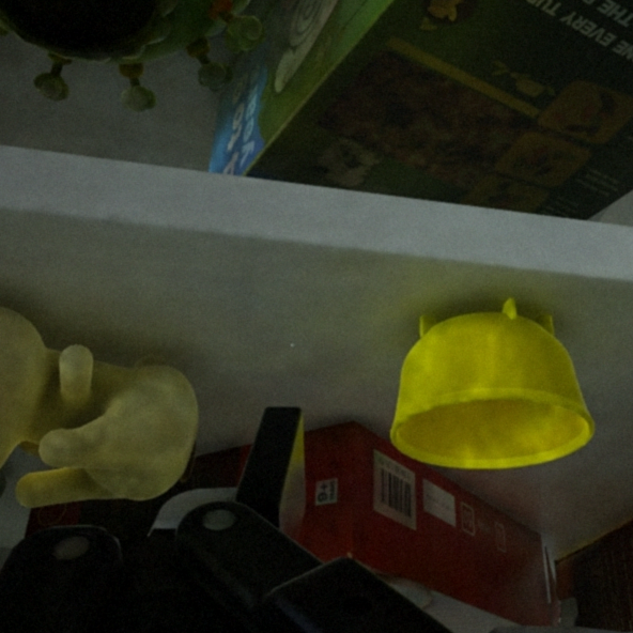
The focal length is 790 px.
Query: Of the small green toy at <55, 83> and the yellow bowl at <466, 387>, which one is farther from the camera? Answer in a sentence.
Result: When the yellow bowl at <466, 387> and the small green toy at <55, 83> are compared by camera distance, the farther is the small green toy.
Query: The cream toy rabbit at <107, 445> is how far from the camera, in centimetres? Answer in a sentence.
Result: In camera coordinates, the cream toy rabbit at <107, 445> has a depth of 22.8 centimetres.
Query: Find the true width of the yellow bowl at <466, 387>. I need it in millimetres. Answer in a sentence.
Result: The true width of the yellow bowl at <466, 387> is 52 millimetres.
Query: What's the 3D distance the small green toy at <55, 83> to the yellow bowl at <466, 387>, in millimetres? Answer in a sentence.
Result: Measured in 3D, the distance from the small green toy at <55, 83> to the yellow bowl at <466, 387> is 370 millimetres.
